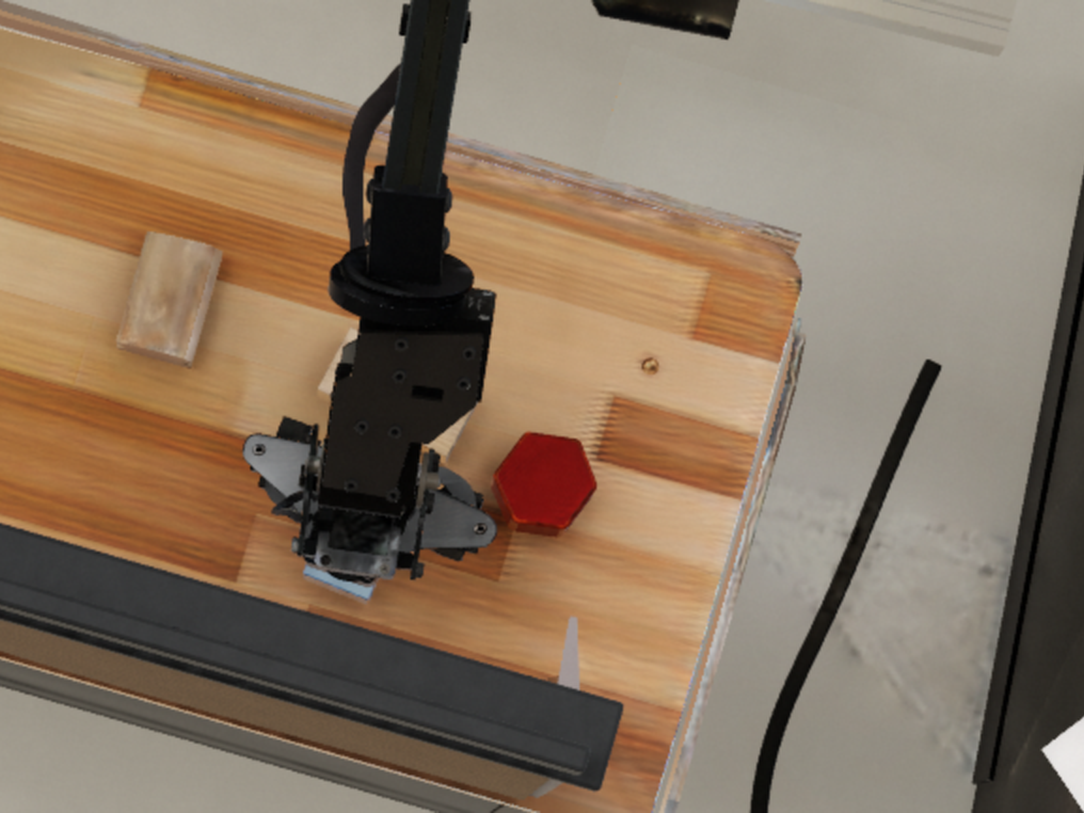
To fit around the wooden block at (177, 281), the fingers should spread 0.1ft.
